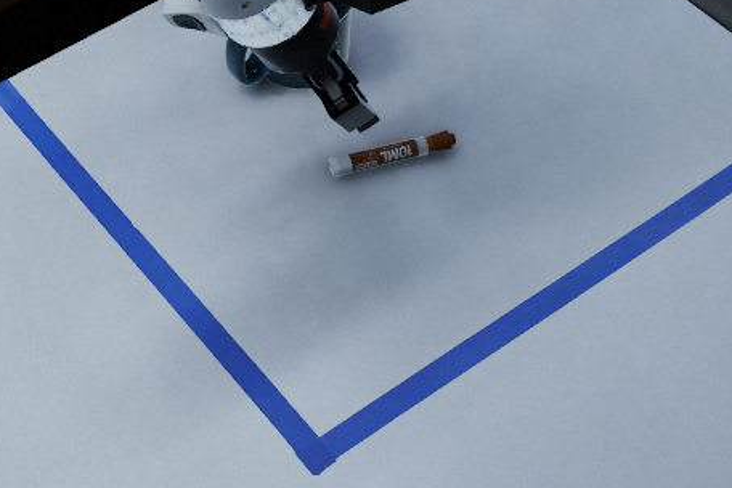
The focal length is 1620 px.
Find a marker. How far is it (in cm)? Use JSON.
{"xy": [374, 154], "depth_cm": 148.8}
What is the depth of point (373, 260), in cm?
143.1
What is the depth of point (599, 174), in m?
1.487
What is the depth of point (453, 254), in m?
1.433
